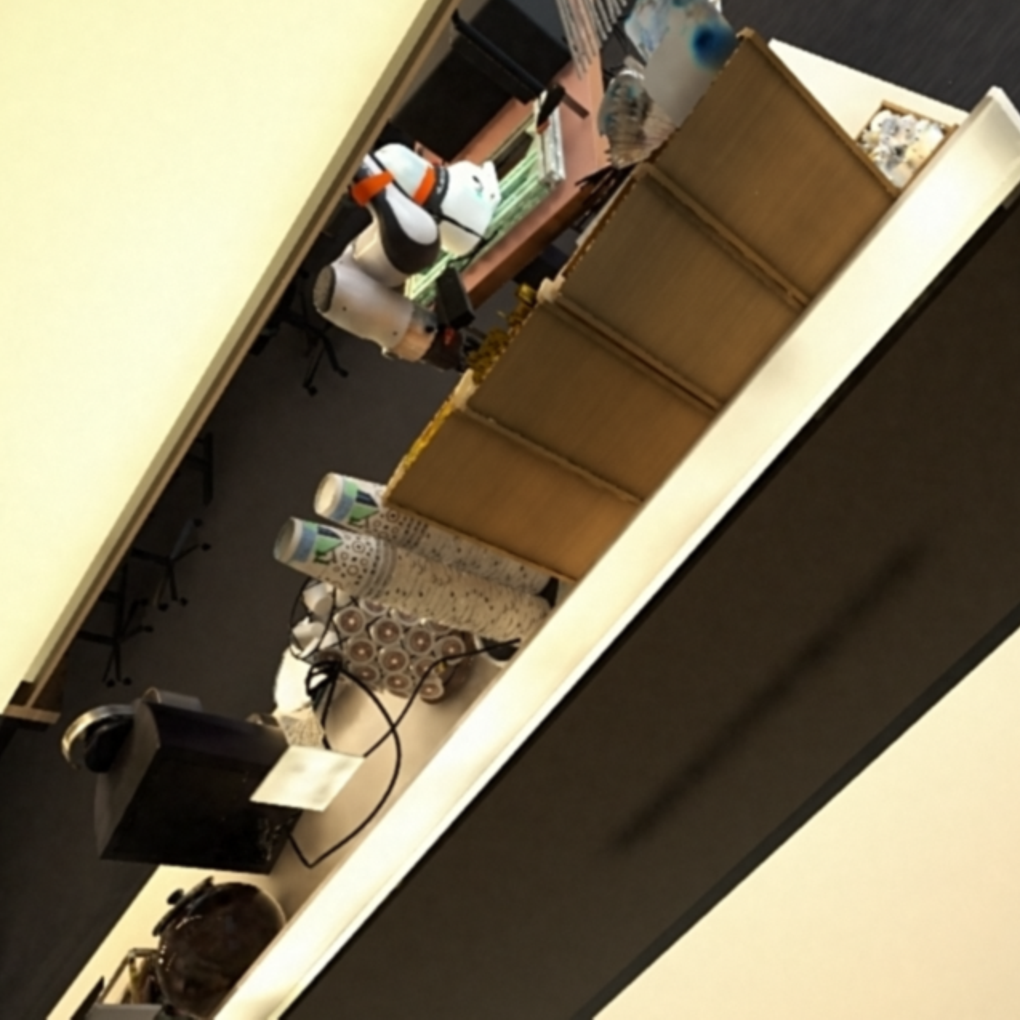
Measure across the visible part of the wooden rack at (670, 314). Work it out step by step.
Real size ≈ 16.3 cm
Opposite edges: (627, 348), (722, 236)
Size in pixels = √((722 − 627)² + (348 − 236)²) = 147 px
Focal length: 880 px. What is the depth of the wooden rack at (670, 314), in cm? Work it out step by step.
Distance = focal length × real size / size in pixels = 880 × 16.3 / 147 = 97.6 cm
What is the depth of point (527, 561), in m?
1.25
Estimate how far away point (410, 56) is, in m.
0.77
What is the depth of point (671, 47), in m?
0.88
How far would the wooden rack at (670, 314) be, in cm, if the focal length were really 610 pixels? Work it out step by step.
Distance = focal length × real size / size in pixels = 610 × 16.3 / 147 = 67.6 cm
